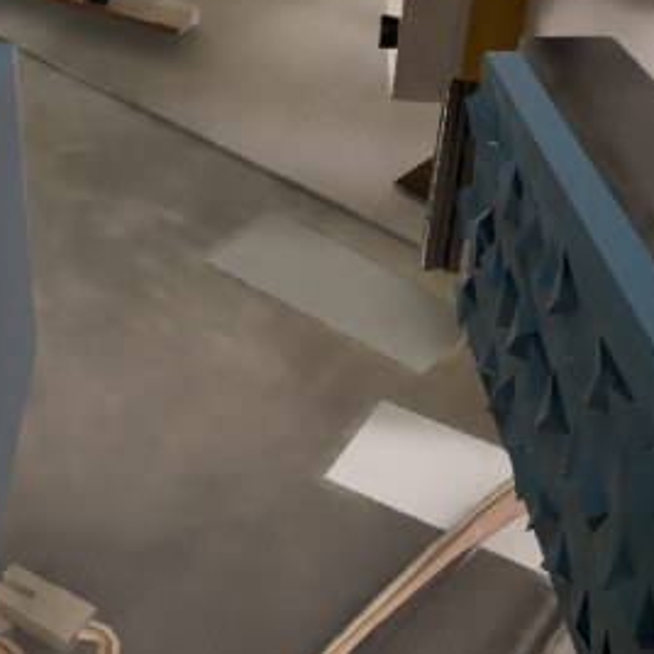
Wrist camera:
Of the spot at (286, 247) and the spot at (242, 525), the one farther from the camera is the spot at (286, 247).
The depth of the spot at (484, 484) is 23.6 centimetres.
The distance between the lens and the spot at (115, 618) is 20.4 centimetres.
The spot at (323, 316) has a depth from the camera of 26.0 centimetres.
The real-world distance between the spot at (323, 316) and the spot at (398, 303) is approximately 1.4 centimetres.
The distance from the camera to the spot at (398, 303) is 26.6 centimetres.
